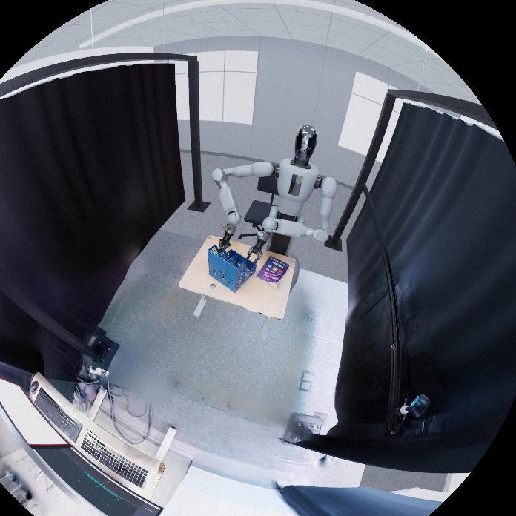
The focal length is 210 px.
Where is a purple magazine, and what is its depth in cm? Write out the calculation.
Pixel: (269, 273)
Edge pixels: (263, 265), (283, 276)
Apparent span = √((283 - 263)² + (276 - 265)²) = 23 px
Real span ≈ 18.3 cm
Distance from the camera = focal length · real span / apparent span = 210 · 18.3 / 23 = 167.1 cm
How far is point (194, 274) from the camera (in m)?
1.599
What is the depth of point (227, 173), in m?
1.396
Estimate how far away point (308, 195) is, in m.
1.263
